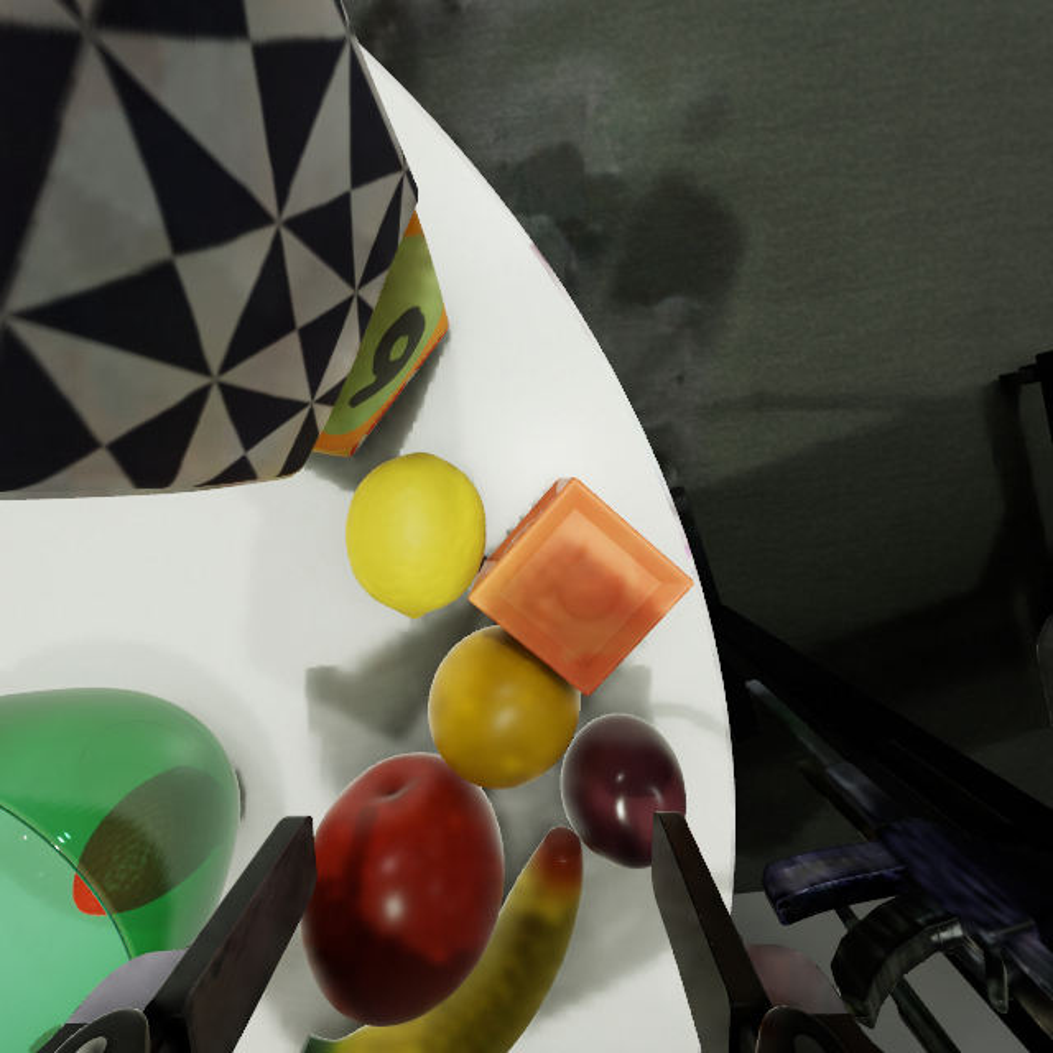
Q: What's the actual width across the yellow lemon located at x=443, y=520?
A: About 5.0 centimetres.
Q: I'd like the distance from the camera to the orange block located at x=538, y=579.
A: About 13.3 centimetres.
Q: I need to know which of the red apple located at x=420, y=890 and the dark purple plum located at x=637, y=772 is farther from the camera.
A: The dark purple plum.
